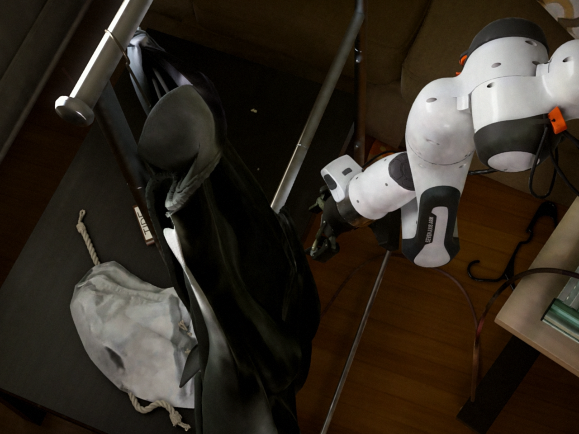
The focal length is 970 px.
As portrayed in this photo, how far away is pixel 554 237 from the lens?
1.706 meters

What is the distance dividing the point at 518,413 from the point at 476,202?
56.7 centimetres

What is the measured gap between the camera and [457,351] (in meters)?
2.401

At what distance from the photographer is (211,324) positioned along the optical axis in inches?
34.41

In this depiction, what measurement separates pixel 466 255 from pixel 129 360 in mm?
997

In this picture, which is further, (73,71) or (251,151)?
(73,71)

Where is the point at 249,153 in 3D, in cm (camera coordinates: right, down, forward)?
(-9.0, -14.3, 215.4)

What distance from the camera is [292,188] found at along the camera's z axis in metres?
2.111

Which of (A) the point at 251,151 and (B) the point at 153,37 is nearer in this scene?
(A) the point at 251,151

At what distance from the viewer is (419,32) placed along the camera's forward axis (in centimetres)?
226.7

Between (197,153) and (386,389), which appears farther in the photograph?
(386,389)

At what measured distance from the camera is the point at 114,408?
1.930 m

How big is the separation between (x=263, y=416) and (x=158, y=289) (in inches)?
39.66

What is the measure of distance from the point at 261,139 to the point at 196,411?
1.002 metres

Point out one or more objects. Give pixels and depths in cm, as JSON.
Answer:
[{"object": "hanger", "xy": [547, 206], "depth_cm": 254.7}, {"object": "metal clothes rack", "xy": [89, 90], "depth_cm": 82.8}, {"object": "thick twisted rope", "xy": [173, 413], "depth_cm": 190.0}]

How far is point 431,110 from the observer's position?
1361mm

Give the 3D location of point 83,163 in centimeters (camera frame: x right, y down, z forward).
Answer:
(-46.2, -12.0, 216.7)

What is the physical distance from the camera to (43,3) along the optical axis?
8.995 ft
